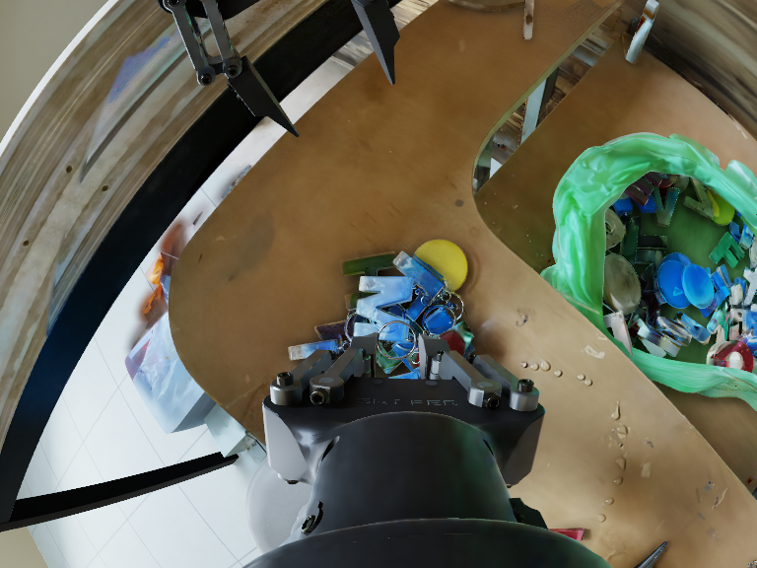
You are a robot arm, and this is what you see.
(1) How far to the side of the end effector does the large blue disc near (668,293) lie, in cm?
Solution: 25.2cm to the right, roughly.
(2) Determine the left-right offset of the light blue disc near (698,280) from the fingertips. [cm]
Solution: 29.2cm to the right to line up with the light blue disc near (698,280).
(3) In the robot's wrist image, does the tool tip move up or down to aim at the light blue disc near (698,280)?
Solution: Up, in its own frame.
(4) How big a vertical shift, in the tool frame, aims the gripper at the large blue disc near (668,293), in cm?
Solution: Shift 1.6cm up to line up.
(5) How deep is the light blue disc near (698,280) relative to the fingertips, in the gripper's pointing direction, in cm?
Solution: That'd be 5.6cm.
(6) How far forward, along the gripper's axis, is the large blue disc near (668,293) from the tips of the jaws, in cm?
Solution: Roughly 5.8cm ahead of the tips.
